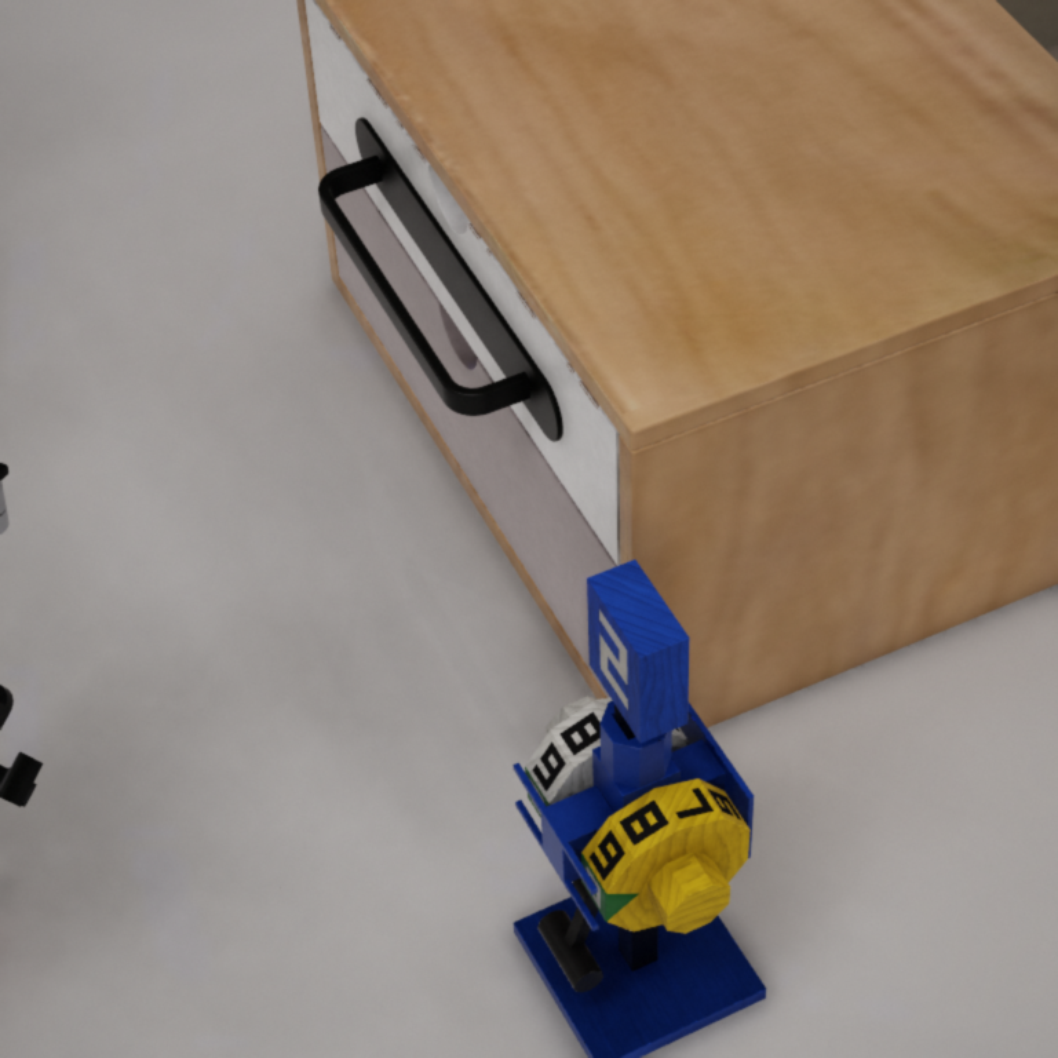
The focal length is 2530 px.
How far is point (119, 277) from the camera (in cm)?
132.4
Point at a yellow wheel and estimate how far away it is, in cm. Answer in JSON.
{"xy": [659, 845], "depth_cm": 91.1}
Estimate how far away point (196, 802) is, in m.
1.098
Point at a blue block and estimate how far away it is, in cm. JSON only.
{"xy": [628, 631], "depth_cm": 85.8}
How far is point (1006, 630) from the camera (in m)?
1.146
